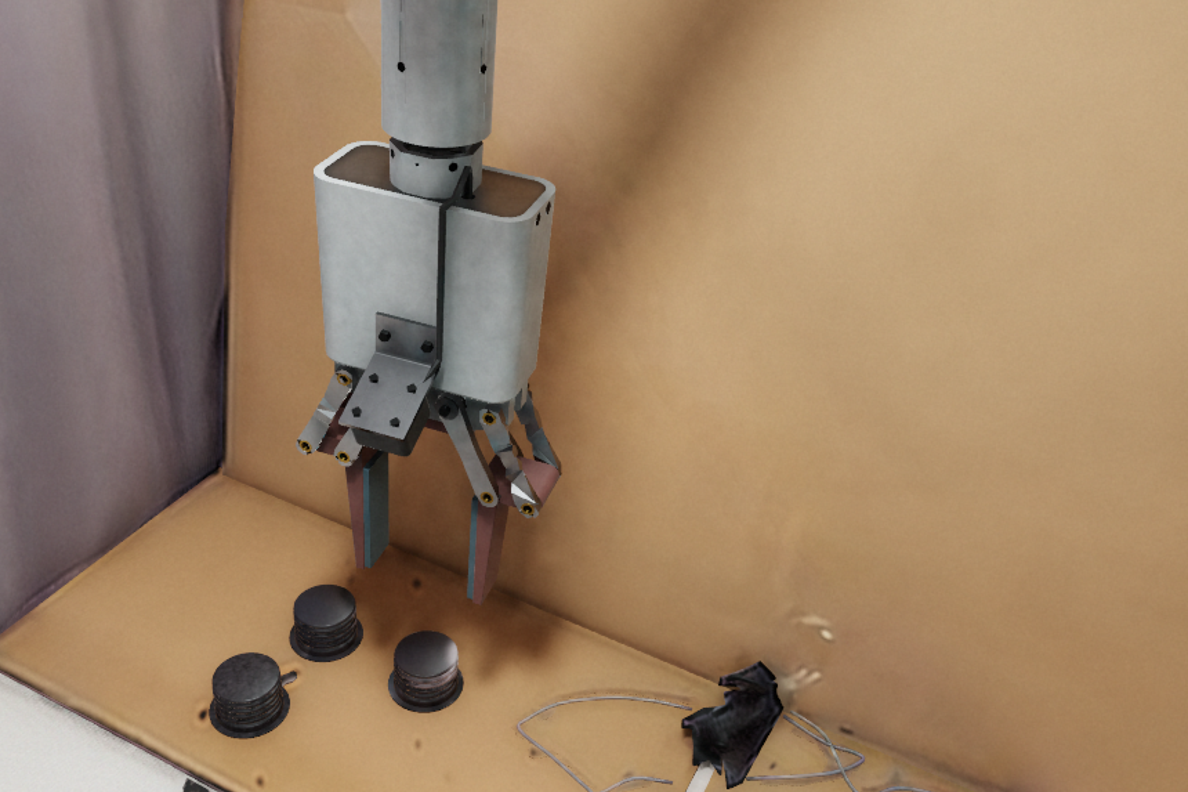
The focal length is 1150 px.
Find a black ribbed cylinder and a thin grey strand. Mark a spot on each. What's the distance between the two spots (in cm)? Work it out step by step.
Black ribbed cylinder: at (245, 709), depth ~ 54.7 cm
Thin grey strand: at (833, 773), depth ~ 56.3 cm
Gap across the image ~ 28.5 cm
Depth gap = 56.3 - 54.7 = 1.6 cm
Distance = sqrt(gap across the image**2 + depth gap**2) = sqrt(28.5**2 + 1.6**2) = 28.5 cm
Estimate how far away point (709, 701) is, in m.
0.597
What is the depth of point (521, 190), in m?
0.433
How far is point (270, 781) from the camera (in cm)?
53.4
